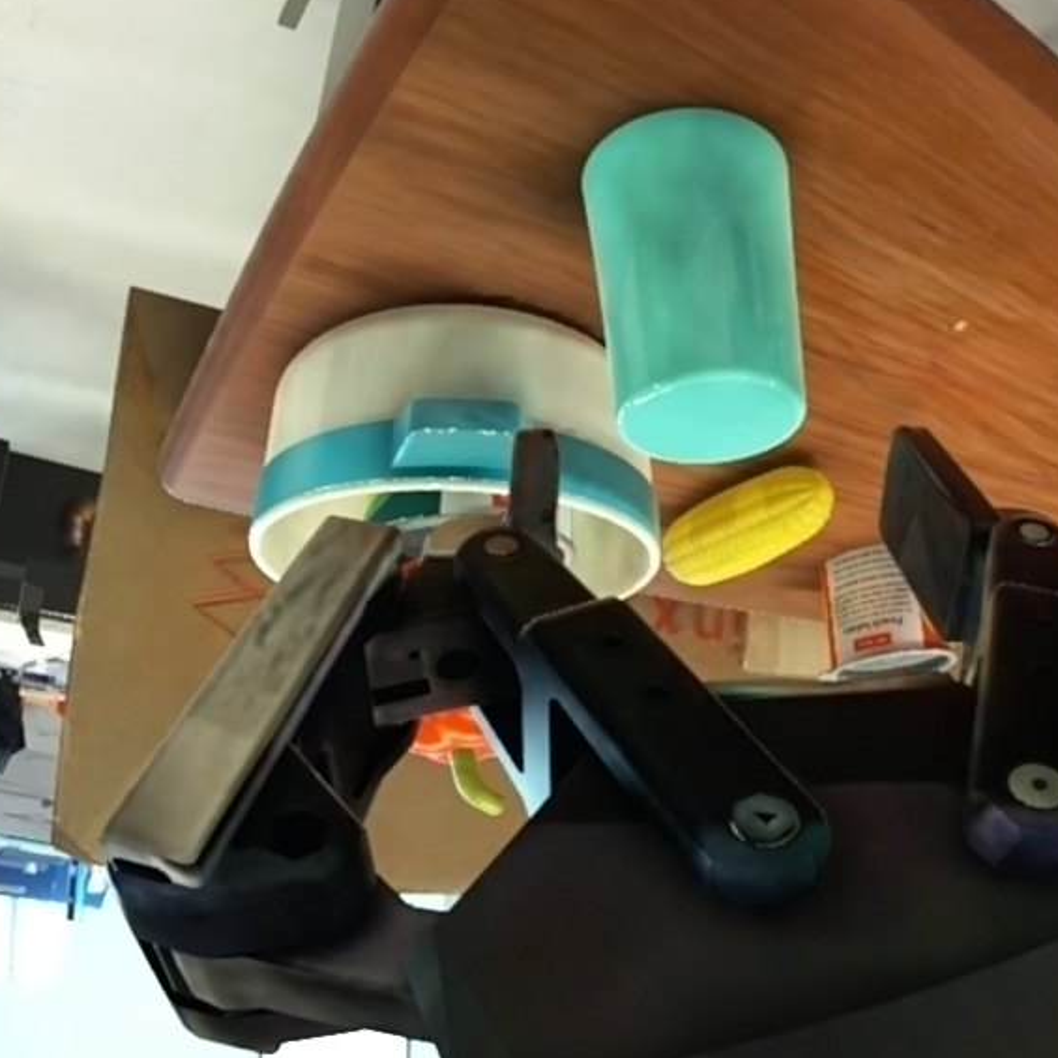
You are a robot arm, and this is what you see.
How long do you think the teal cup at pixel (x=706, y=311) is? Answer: 7.7 cm
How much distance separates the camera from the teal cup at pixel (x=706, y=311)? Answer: 17.9 cm
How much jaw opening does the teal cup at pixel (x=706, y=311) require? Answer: 4.1 cm
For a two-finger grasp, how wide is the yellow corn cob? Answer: 3.2 cm
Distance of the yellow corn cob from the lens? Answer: 35.9 cm
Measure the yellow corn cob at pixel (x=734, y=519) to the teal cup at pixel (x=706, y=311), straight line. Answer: 19.3 cm
